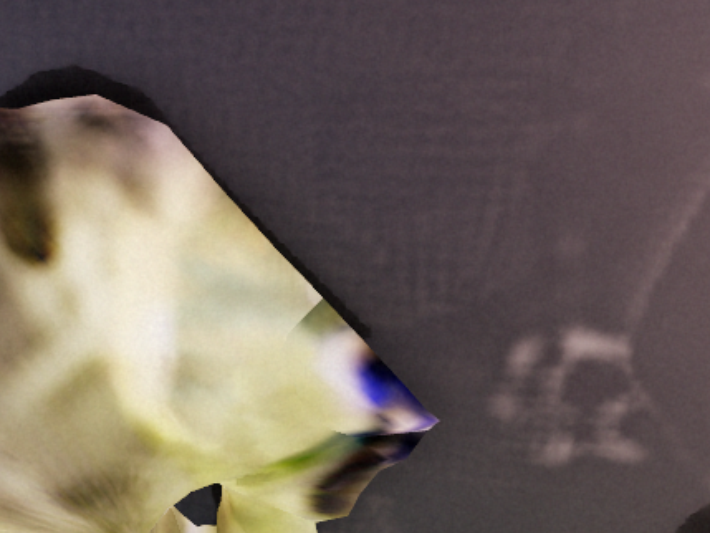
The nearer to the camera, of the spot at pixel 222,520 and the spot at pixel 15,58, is the spot at pixel 15,58.
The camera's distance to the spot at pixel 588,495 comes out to 16.7 centimetres.
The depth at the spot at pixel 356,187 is 14.3 centimetres.
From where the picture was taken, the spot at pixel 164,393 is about 15.3 centimetres away.
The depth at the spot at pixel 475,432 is 16.2 centimetres.
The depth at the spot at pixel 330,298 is 15.1 centimetres.
